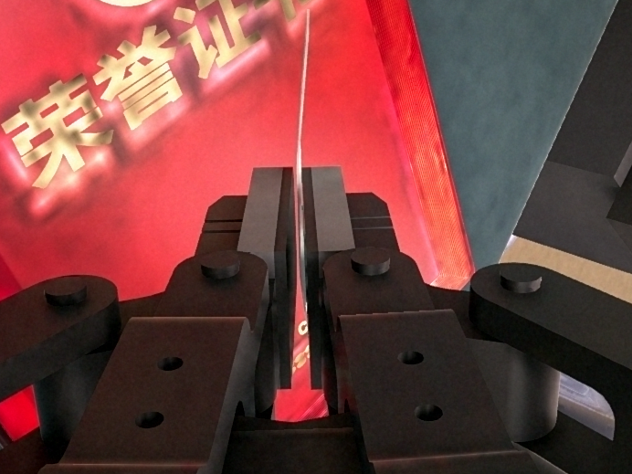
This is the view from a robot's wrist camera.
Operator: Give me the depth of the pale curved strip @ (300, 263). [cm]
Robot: 15.3
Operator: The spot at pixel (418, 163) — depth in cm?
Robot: 28.0
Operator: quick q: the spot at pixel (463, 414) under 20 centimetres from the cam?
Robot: yes
